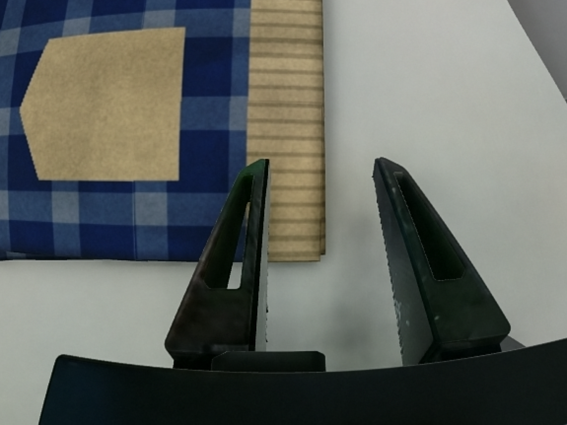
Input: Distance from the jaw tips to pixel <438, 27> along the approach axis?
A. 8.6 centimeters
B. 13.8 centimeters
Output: A
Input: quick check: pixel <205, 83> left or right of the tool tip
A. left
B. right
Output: A
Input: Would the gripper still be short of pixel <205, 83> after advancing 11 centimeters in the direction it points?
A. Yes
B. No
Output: B
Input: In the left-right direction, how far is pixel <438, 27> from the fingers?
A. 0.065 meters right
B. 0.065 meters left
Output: A
